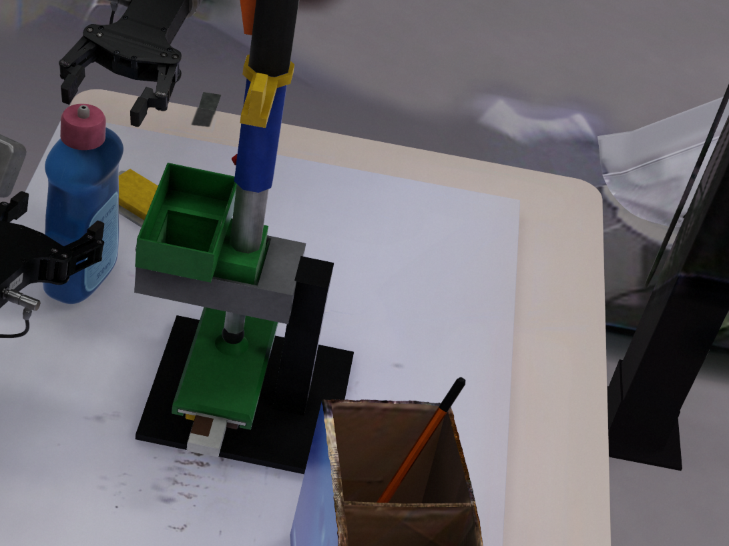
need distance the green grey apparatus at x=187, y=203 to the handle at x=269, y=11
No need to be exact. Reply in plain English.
The real-world distance between the green grey apparatus at x=187, y=203 and the handle at x=269, y=11 is approximately 23 cm.

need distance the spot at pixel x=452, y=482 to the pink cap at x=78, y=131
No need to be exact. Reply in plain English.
The real-world distance between the spot at pixel x=452, y=482 and the pink cap at x=78, y=131 is approximately 44 cm.

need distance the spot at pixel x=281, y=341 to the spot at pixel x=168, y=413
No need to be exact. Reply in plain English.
The real-world distance between the spot at pixel x=281, y=341 and the spot at pixel x=168, y=413 is approximately 14 cm.

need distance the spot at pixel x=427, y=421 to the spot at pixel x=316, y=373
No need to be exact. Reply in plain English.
The real-world distance between the spot at pixel x=427, y=421 and the spot at pixel x=316, y=373 is approximately 23 cm.

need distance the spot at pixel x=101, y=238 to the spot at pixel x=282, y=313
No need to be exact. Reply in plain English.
The real-world distance between the spot at pixel x=101, y=238 and the spot at pixel x=282, y=313 is approximately 19 cm.

